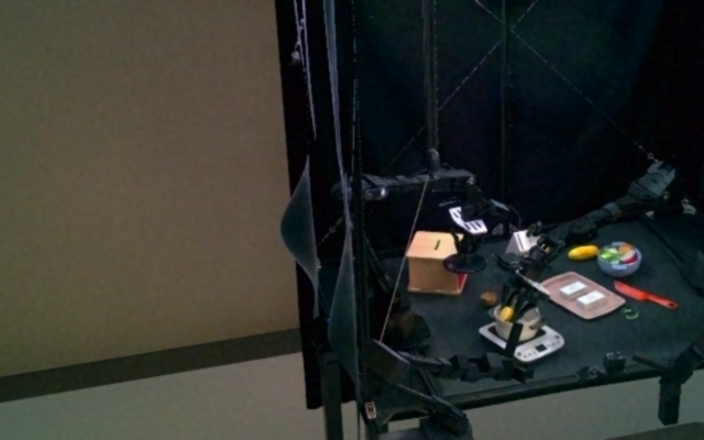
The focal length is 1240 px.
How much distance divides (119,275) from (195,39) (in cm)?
88.3

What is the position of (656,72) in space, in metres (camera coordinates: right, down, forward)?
(0.875, -0.426, 3.573)

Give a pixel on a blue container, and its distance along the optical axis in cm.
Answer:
[611, 268], 341.4 cm

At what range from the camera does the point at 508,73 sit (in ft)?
11.283

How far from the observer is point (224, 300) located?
174.61 inches

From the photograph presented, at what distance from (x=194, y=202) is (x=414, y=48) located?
1.195 meters

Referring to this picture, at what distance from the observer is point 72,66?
3.945 m

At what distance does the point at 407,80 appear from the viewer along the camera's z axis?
11.178ft

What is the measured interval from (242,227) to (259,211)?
80 mm

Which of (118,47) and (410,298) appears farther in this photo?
(118,47)

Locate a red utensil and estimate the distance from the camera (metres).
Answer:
[623, 287], 3.388 metres

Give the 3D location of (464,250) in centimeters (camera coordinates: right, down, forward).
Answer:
(28.9, 7.8, 318.4)

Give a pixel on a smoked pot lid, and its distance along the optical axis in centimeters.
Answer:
[458,264], 321.9 centimeters

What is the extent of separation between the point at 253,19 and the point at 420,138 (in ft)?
2.764

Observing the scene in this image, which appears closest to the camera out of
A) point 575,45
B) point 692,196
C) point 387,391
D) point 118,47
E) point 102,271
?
point 387,391

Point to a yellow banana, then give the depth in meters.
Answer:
[581,250], 3.524 meters

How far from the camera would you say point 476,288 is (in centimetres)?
342.8

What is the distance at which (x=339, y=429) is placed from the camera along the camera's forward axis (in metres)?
3.782

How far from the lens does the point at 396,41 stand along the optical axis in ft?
10.990

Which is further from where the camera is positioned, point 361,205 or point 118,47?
point 118,47

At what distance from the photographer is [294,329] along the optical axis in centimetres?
454.5
